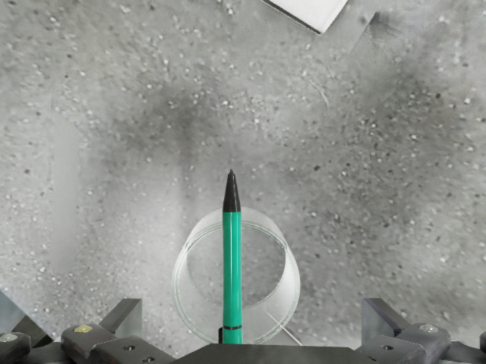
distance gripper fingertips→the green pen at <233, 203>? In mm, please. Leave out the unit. 76
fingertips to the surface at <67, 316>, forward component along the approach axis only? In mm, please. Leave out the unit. 160
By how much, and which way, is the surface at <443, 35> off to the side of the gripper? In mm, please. right 154
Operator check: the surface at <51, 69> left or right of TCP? left
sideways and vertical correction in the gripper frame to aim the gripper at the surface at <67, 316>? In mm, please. left 141 and down 52
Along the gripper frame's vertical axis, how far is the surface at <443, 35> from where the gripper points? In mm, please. up 169
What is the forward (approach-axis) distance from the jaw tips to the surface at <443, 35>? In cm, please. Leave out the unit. 16.5
